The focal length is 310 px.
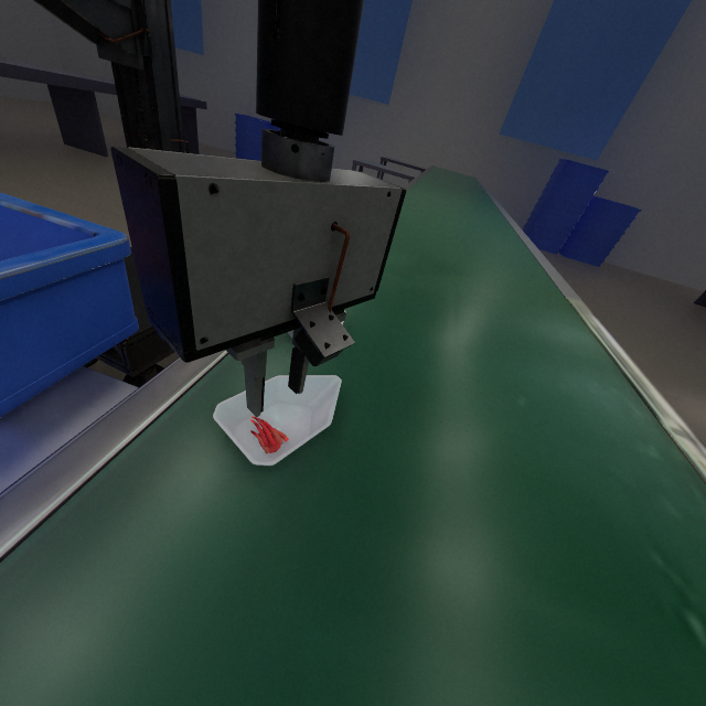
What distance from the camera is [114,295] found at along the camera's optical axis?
0.331 meters

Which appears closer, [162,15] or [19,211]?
[19,211]

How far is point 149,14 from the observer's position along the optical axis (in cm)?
77.3

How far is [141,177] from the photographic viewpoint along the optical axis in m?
0.111

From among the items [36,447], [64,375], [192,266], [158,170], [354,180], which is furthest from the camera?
[64,375]

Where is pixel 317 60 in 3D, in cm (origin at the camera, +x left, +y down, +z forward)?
(1.4, -11.7, 12.2)

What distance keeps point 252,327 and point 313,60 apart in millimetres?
119

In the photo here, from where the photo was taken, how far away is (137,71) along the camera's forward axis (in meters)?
0.876

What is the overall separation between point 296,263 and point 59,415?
0.275 m

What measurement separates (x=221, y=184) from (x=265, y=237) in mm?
30

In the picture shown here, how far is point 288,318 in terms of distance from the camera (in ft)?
0.615

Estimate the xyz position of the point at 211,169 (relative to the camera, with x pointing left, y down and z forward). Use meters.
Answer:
(0.058, -0.075, 0.125)

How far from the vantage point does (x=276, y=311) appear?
0.580 ft

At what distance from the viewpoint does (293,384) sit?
0.271 meters

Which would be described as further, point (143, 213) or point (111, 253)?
point (111, 253)

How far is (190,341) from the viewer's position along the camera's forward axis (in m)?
0.145

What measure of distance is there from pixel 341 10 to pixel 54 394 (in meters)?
0.367

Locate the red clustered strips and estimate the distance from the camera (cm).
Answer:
(274, 441), 28.1 cm
